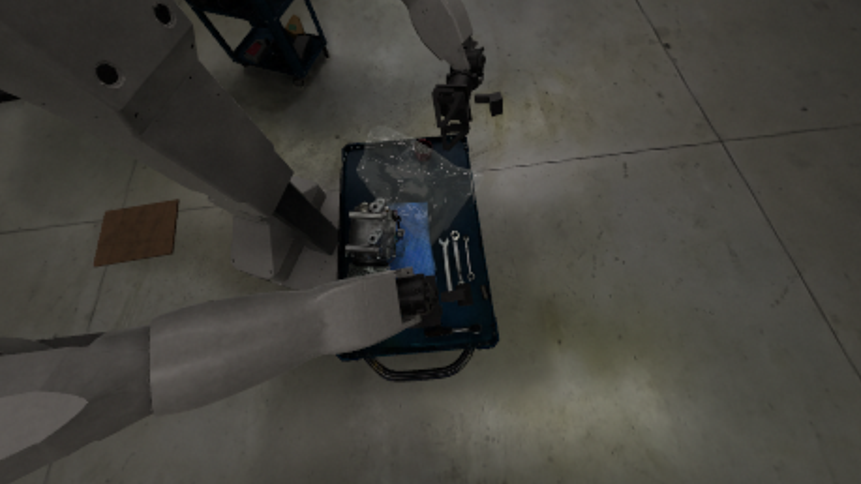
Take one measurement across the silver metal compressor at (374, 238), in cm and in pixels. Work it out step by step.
Real span ≈ 13.8 cm
Edges: (348, 238), (403, 238)
Apparent span = 403 - 348 = 55 px
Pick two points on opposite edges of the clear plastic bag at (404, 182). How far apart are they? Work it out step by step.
Real span ≈ 35.1 cm
Edges: (360, 159), (458, 211)
Apparent span = sqrt((458 - 360)^2 + (211 - 159)^2) = 111 px
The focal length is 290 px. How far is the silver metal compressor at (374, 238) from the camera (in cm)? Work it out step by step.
Distance = focal length * real span / apparent span = 290 * 13.8 / 55 = 72.8 cm
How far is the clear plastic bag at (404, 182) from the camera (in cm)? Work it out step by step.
Distance = focal length * real span / apparent span = 290 * 35.1 / 111 = 91.7 cm
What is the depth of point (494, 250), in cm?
158.2
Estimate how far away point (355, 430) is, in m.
1.307
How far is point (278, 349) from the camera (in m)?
0.316
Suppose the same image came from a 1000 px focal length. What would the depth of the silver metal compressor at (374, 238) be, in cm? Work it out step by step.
Distance = focal length * real span / apparent span = 1000 * 13.8 / 55 = 250.9 cm
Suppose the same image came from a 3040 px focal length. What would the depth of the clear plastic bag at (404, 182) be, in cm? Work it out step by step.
Distance = focal length * real span / apparent span = 3040 * 35.1 / 111 = 961.3 cm
